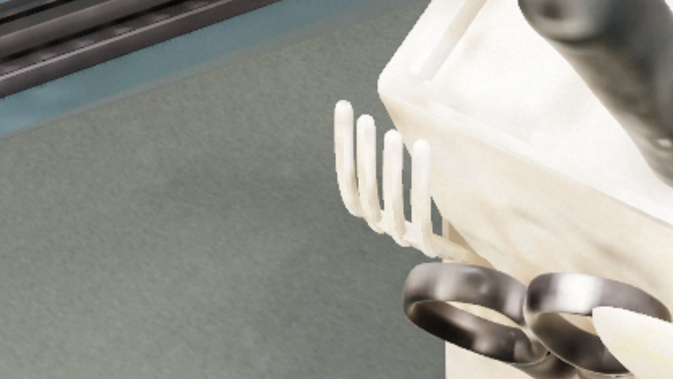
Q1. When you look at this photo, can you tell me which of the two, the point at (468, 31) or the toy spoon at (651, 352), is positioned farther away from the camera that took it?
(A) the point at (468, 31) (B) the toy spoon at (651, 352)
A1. A

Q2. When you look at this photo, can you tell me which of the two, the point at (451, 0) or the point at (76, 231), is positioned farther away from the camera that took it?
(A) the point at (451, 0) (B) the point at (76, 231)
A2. B

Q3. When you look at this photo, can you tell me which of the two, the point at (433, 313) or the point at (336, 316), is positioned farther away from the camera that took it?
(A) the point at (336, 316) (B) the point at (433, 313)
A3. A

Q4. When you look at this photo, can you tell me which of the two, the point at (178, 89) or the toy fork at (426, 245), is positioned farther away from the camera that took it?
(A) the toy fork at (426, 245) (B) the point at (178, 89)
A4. B

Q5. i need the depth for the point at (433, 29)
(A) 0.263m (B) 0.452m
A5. A

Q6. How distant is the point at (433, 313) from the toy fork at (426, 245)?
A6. 0.012m

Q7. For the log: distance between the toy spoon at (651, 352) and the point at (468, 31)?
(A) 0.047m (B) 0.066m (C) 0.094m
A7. B

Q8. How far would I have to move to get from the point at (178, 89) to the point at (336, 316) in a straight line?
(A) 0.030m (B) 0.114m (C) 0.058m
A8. B

